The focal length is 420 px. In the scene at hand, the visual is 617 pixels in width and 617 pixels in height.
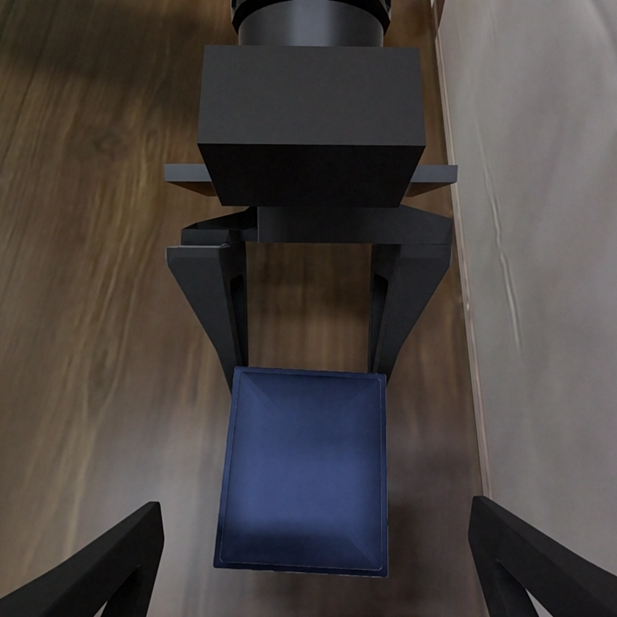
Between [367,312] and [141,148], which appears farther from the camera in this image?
[141,148]

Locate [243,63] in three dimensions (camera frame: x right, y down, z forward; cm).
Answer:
(-1.3, -4.7, 8.2)

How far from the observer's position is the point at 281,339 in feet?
0.897

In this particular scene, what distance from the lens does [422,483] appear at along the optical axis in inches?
9.61

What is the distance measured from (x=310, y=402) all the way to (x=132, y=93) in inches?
12.61

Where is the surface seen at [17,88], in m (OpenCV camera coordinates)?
(-0.237, -0.179, 0.346)

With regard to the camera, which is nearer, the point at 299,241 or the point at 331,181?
the point at 331,181

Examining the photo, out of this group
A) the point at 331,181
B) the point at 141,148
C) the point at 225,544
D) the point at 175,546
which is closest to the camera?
the point at 331,181

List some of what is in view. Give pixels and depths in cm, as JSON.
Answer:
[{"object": "dark blue ring box", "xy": [280, 425], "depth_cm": 14.6}]

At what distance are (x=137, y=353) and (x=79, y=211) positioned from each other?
0.119 meters

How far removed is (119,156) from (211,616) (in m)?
0.309

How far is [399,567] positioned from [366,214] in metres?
0.192

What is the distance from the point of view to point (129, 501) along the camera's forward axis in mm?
240

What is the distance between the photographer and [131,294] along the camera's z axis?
0.284m

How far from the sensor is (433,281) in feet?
0.518

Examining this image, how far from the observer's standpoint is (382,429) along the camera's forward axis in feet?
0.502

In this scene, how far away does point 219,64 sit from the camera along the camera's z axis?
0.082 m

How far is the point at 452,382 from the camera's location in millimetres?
265
